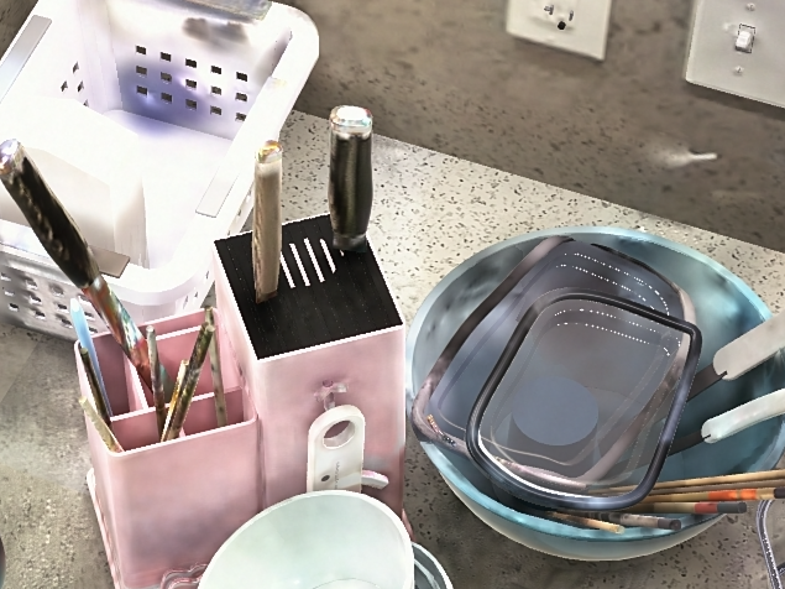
How far away from the viewer does the pale bowl @ x=325, y=582 sit (centimeters)? 153cm
How far away from the viewer does the clear container lid @ x=587, y=411 sit (centimeters)? 155cm
How far away from the viewer does the white peeler sit (centimeters)? 151cm
Would you mind estimating how wide the clear container lid @ x=587, y=411 is (centimeters)? 13cm
